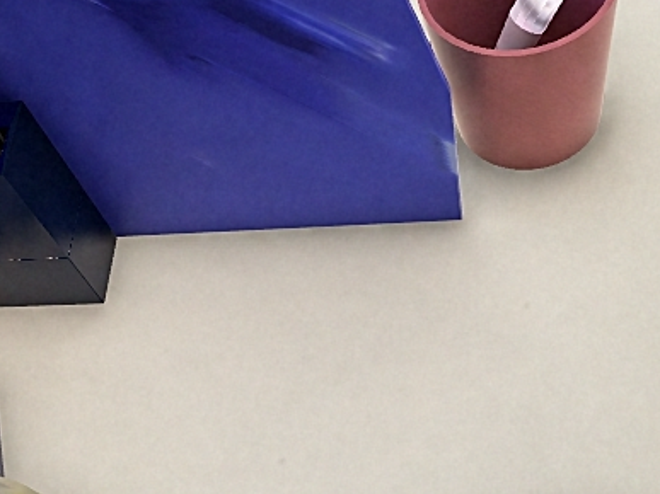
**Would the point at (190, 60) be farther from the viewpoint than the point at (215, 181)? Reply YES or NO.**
NO

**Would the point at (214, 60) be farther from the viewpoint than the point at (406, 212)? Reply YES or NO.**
NO

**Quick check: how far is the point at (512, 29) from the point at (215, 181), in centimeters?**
9.9 cm

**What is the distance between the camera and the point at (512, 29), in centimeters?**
32.9 cm

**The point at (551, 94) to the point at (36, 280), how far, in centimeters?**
16.5 cm

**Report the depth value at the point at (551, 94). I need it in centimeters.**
31.3 cm

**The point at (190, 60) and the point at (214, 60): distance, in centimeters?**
0.6 cm

